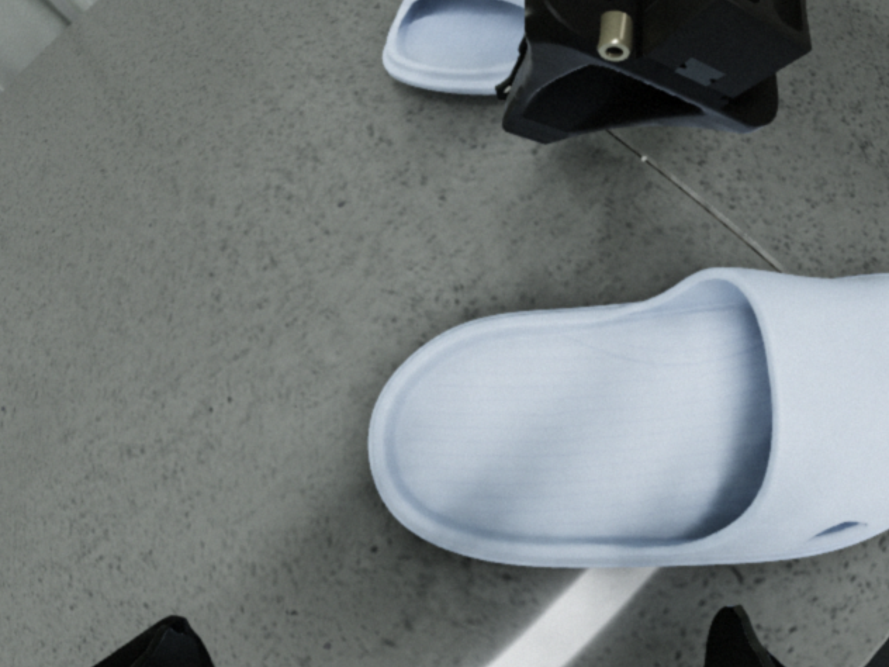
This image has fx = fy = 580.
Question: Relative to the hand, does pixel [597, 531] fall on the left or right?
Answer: right

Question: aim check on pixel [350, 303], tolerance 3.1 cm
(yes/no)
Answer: no

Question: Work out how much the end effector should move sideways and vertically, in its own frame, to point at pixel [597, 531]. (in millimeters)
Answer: right 39 mm, then down 31 mm

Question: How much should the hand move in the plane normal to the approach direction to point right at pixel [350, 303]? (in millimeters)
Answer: left 53 mm, then up 28 mm

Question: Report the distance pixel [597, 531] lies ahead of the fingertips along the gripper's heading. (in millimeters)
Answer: 83 mm

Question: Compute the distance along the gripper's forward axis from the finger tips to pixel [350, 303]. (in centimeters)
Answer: 15 cm

